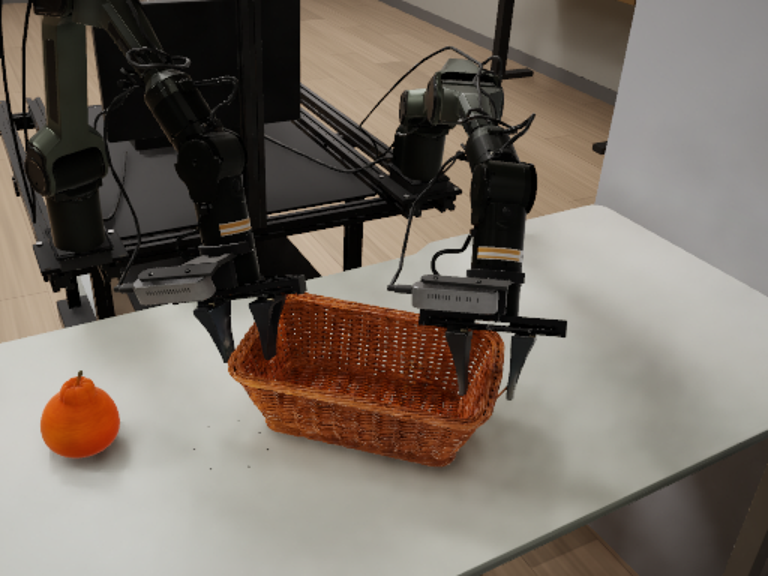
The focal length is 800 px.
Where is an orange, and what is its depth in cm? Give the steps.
Pixel: (78, 416)
Endpoints: (52, 397), (107, 446)
Span in pixels = √((107 − 52)² + (446 − 397)²) = 74 px
Real span ≈ 8.1 cm
Depth = focal length × real span ÷ span in pixels = 800 × 8.1 ÷ 74 = 87.6 cm
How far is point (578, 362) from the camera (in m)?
1.100
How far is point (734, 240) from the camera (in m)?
1.319
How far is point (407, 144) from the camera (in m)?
1.403
